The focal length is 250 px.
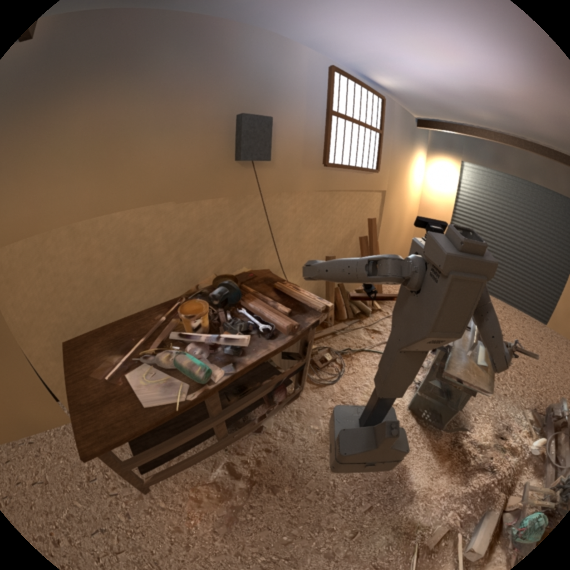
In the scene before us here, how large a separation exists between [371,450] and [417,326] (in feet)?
2.779

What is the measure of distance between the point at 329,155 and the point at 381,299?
149.2 centimetres

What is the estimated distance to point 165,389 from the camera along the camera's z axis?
3.421 ft

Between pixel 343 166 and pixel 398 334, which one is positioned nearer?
pixel 398 334

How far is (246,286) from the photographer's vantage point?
182.0 centimetres

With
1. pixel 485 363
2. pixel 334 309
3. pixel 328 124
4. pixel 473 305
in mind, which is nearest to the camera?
pixel 473 305

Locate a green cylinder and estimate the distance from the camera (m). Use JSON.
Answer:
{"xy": [187, 368], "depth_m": 1.086}

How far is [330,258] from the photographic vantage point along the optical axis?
112.52 inches

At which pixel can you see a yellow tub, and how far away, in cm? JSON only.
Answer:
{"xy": [191, 309], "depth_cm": 134.7}

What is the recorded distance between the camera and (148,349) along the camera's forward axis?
48.91 inches

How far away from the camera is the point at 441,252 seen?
0.719m

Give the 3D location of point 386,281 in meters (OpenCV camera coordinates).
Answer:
(0.407, -0.015, 0.953)

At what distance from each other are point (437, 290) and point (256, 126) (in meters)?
1.549

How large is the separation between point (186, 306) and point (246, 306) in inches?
16.51

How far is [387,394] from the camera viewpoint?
4.117 feet

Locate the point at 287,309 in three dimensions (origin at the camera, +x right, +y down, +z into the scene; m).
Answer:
(0.016, 0.160, 1.608)

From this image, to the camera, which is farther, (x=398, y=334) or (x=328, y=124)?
(x=328, y=124)

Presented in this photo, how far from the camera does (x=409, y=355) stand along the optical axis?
110.2cm

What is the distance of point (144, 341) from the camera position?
131.1cm

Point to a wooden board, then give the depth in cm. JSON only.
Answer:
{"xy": [162, 394], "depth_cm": 101.6}
